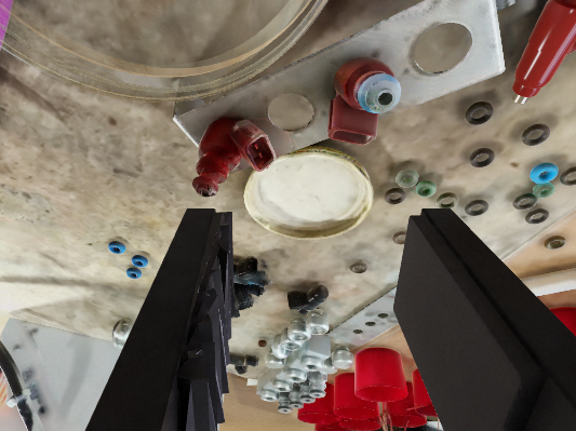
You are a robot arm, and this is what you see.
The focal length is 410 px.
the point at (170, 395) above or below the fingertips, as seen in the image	Below
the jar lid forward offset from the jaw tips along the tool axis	0.169 metres
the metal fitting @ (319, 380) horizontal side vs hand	Right
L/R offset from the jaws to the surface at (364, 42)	0.023 metres right
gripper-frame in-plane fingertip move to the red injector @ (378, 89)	0.024 metres right / 0.031 metres up
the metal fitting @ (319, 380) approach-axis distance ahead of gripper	0.251 metres
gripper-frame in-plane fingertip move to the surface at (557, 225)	0.187 metres right / 0.079 metres down
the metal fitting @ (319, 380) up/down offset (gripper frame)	0.325 metres down
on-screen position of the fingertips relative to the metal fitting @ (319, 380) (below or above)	Above
